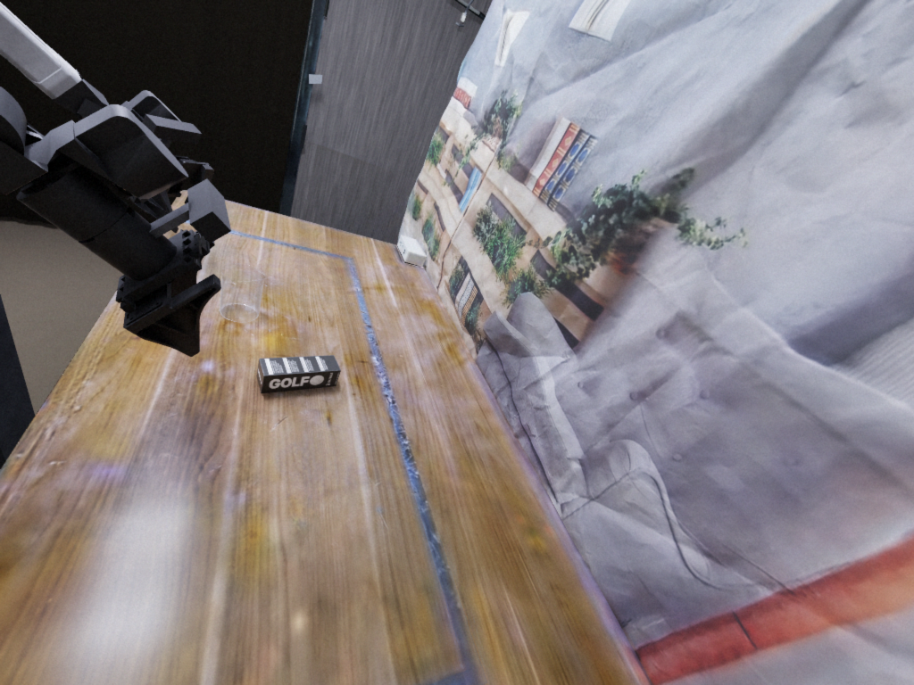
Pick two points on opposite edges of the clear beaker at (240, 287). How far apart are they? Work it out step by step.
Real size ≈ 11.7 cm
Endpoints: (235, 321), (244, 264)
Size in pixels = √((244 − 235)² + (321 − 264)²) = 58 px
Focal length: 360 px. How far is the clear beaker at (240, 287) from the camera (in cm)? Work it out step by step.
Depth = focal length × real size / size in pixels = 360 × 11.7 / 58 = 72.6 cm
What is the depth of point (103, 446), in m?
0.456
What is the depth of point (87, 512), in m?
0.399
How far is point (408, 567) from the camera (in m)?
0.487
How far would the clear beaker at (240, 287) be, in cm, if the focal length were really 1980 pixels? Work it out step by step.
Depth = focal length × real size / size in pixels = 1980 × 11.7 / 58 = 399.4 cm
